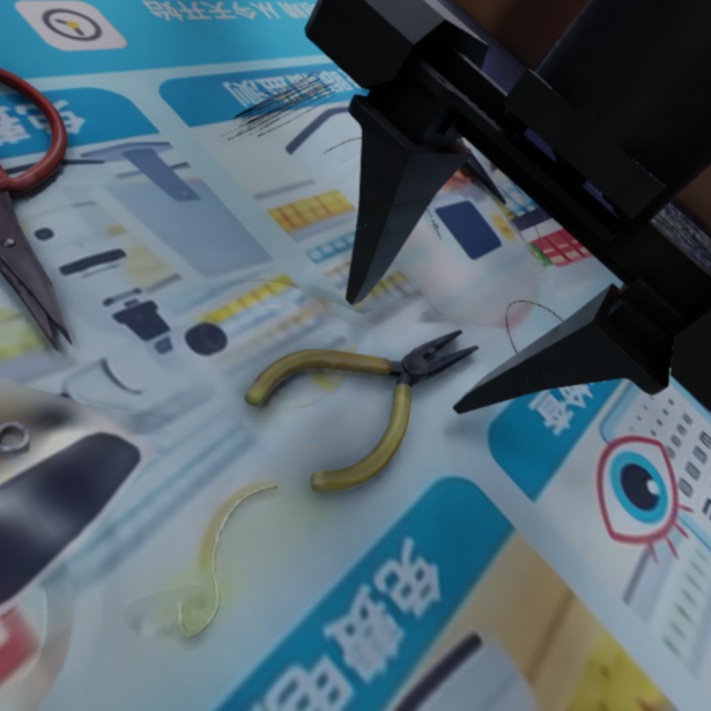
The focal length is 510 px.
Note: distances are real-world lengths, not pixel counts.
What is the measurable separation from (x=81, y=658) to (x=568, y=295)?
0.34 meters

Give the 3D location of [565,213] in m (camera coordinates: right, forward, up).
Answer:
(0.068, 0.168, 0.045)

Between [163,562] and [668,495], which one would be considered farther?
[668,495]

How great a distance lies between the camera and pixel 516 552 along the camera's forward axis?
22.3 centimetres

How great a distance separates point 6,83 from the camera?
0.25 meters

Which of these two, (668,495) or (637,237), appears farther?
(668,495)

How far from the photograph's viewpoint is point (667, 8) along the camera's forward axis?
124 millimetres

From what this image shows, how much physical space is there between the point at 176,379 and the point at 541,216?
31.5cm

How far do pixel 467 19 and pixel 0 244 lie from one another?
1.907 feet

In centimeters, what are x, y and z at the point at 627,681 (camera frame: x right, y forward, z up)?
(11.4, 21.0, -13.7)

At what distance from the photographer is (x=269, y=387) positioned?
0.21m

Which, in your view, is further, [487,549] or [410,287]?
[410,287]

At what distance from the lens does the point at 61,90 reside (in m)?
0.27

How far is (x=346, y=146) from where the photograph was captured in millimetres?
346

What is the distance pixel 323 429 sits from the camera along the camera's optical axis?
218 mm

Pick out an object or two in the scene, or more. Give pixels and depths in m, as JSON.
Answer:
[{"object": "small yellow handled pliers", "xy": [368, 469], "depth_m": 0.206}, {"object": "thin pale yellow strand", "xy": [194, 634], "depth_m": 0.155}]

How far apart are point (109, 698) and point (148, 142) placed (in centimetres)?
25.0

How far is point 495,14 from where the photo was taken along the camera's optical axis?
582 mm
